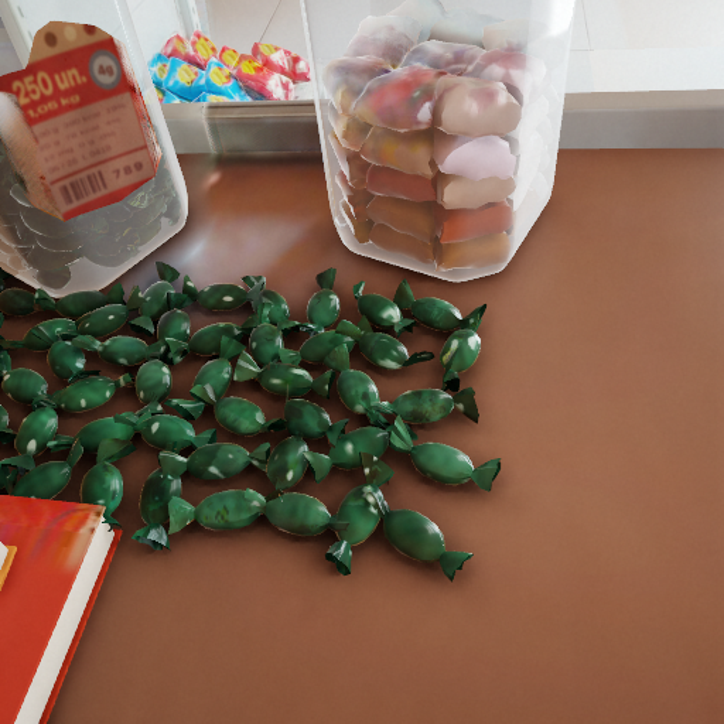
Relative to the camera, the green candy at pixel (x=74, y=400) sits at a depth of 0.336 meters.
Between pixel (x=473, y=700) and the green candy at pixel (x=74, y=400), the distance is 0.220 meters.
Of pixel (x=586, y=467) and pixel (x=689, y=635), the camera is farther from pixel (x=586, y=467).
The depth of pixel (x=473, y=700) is 0.241 meters.
